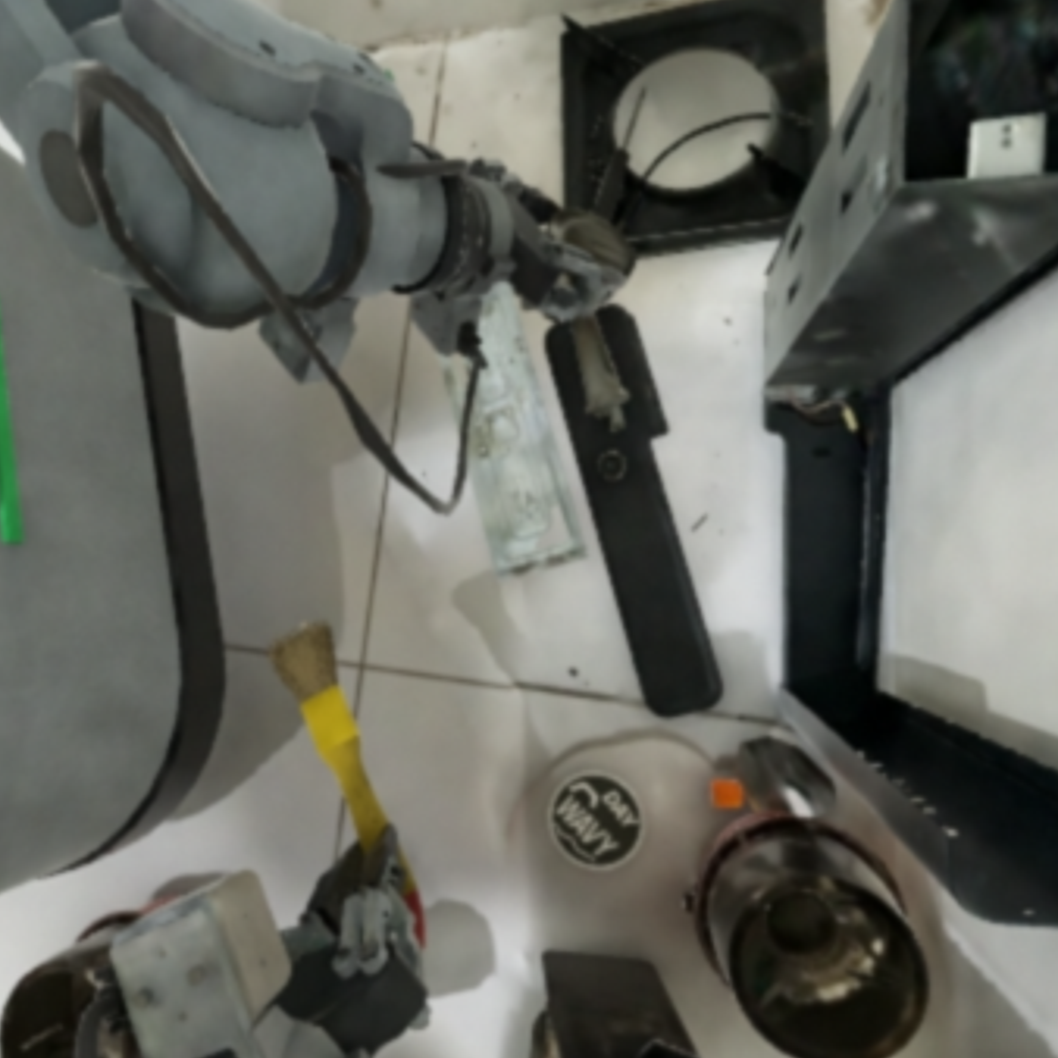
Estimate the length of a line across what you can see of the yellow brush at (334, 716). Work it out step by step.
Real span ≈ 12.8 cm
Opposite edges: (291, 630), (387, 822)
Apparent span = √((387 - 291)² + (822 - 630)²) = 215 px
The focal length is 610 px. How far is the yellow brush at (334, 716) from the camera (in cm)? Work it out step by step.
Depth = focal length · real span / apparent span = 610 · 12.8 / 215 = 36.3 cm
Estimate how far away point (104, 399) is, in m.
0.438
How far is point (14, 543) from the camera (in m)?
0.349
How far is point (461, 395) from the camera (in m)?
0.537
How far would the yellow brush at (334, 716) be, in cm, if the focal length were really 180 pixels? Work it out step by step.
Depth = focal length · real span / apparent span = 180 · 12.8 / 215 = 10.7 cm
